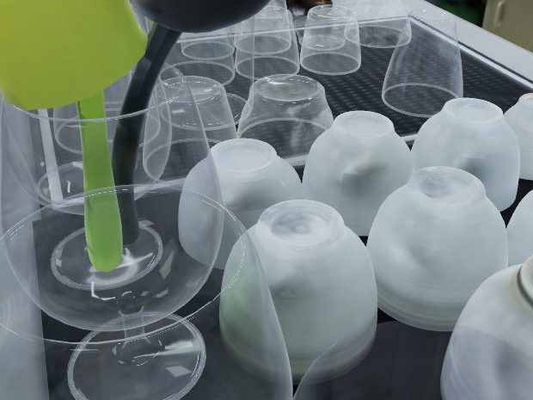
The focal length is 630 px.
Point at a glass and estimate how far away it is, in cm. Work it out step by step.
Pixel: (429, 37)
Edges: (422, 8), (422, 116)
Apparent size = 116 - 8 = 108 px
Actual size: about 9.3 cm
Distance from the camera = focal length * actual size / apparent size = 630 * 9.3 / 108 = 54.2 cm
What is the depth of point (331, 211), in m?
0.296
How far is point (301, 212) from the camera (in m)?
0.300
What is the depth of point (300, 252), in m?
0.271
